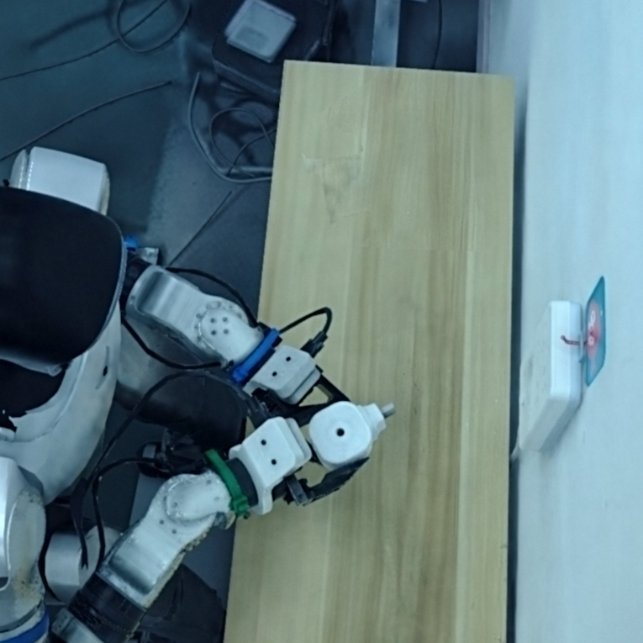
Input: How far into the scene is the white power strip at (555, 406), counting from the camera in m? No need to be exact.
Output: 1.0 metres.
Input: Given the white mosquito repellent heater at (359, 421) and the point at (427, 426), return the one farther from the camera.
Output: The point at (427, 426).
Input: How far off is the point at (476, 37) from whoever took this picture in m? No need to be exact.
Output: 2.2 metres.
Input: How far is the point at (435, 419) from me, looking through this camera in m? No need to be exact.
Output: 1.3 metres.
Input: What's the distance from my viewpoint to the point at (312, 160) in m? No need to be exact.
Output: 1.4 metres.
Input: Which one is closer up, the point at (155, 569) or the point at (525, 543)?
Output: The point at (155, 569).
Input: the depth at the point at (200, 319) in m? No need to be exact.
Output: 1.1 metres.
